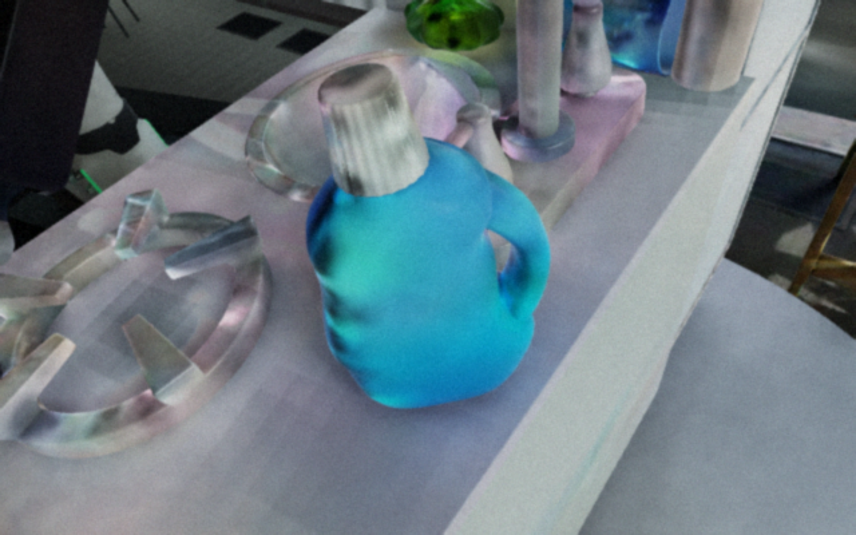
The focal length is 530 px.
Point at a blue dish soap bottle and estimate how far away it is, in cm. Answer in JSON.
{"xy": [381, 288], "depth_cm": 14.3}
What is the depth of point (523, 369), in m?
0.207
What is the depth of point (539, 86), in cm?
23.9
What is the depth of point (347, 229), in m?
0.134
